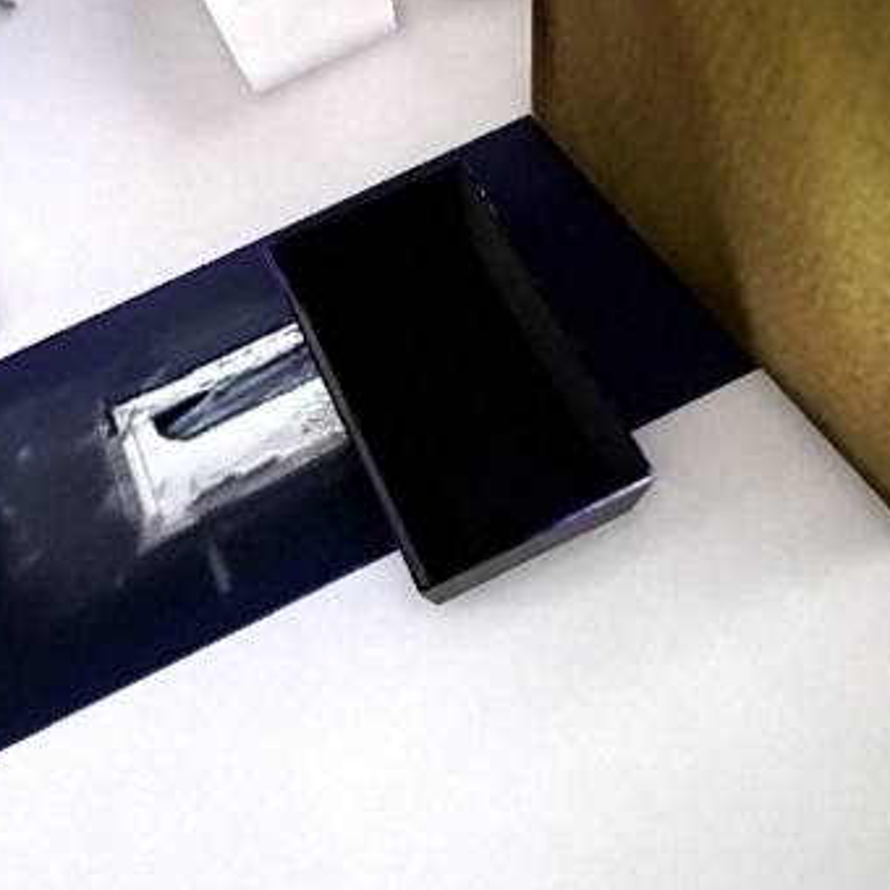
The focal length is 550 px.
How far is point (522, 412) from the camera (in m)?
0.269
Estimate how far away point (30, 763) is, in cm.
24.7
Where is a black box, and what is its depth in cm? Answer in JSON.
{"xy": [467, 354], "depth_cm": 28.0}
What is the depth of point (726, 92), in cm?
20.0
